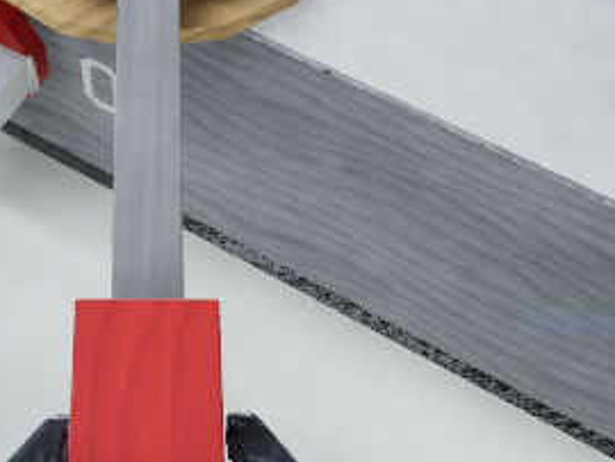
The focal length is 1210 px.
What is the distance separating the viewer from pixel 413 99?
186mm

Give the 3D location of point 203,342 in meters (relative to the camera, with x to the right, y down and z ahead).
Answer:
(-0.011, 0.012, 0.131)

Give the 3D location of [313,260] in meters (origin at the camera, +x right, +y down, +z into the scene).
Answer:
(0.001, 0.006, 0.243)

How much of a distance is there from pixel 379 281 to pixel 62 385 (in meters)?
0.067

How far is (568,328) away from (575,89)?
0.151ft

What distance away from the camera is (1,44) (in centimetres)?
22.3

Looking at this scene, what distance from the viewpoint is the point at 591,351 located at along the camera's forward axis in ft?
0.714

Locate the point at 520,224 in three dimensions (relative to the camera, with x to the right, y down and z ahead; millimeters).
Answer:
(33, -1, 196)

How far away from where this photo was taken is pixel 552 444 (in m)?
0.248

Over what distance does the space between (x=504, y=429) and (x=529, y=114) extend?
84 millimetres

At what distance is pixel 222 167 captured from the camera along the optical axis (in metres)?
0.230

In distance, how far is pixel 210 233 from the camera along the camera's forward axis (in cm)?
25.7

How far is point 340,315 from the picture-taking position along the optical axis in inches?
10.11

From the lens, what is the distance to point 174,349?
0.131 metres

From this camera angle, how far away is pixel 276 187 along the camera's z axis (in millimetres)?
226

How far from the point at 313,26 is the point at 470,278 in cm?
5.6
